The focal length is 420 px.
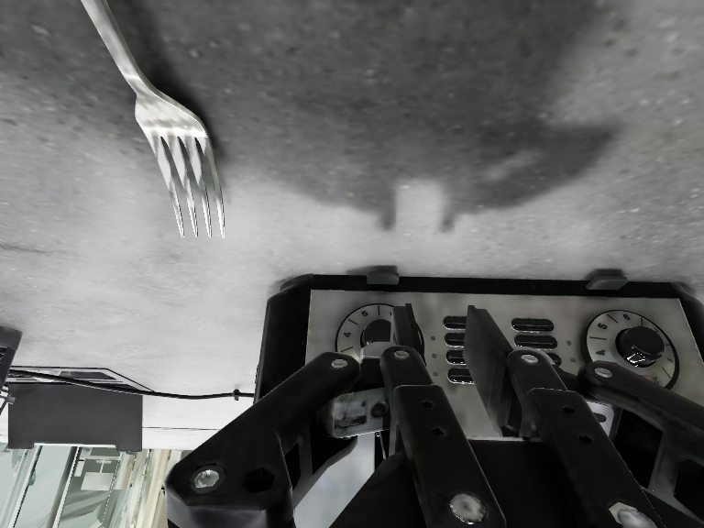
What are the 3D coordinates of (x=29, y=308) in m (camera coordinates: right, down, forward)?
(-0.257, 0.035, 0.336)

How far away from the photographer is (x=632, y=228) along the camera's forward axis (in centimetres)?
21.4

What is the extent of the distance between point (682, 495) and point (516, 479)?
5.1cm

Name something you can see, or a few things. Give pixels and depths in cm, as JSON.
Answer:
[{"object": "black power cord", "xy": [78, 381], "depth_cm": 52.8}, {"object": "silver fork", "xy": [164, 117], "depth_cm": 15.2}]

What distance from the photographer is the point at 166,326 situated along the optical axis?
36.6 cm

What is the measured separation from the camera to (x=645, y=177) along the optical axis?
0.179 meters

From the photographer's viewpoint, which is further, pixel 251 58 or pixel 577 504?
pixel 251 58

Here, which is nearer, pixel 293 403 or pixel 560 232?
pixel 293 403

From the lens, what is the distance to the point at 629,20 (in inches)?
4.76

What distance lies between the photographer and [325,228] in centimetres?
22.1

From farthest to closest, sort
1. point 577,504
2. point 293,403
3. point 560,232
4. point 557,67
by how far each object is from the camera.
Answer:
point 560,232, point 557,67, point 293,403, point 577,504

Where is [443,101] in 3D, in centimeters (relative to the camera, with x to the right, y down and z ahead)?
(3.2, -5.7, 14.7)

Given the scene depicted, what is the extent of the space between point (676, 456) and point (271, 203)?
0.564ft

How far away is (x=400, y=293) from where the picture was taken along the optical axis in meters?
0.256

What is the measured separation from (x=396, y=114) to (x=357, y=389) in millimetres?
98

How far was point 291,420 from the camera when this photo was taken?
9.5 centimetres

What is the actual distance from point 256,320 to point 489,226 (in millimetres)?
208

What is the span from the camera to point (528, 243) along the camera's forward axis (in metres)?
0.229
